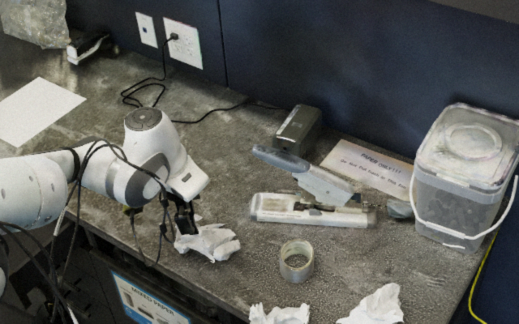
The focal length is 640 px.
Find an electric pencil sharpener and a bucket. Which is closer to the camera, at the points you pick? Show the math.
Electric pencil sharpener: at (302, 117), depth ≈ 169.0 cm
Bucket: at (443, 221), depth ≈ 142.0 cm
Comparison: 142.0 < 169.0
Closer to the camera: bucket
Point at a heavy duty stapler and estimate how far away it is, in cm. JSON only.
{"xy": [342, 207], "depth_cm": 152.3}
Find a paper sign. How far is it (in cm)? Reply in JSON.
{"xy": [392, 181], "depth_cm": 163.1}
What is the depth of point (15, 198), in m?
0.877
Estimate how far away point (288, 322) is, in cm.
133.5
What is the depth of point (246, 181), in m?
1.664
